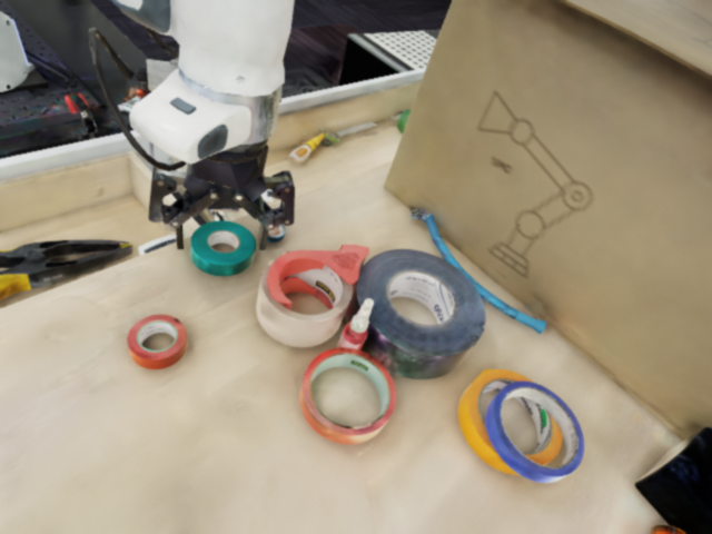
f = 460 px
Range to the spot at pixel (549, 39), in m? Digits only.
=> 0.470
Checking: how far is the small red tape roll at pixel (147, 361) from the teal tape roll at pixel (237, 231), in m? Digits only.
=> 0.190
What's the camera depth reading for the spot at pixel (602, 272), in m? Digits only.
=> 0.525
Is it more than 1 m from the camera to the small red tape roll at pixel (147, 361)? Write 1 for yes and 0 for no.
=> 0
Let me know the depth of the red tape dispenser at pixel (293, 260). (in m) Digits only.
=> 0.497
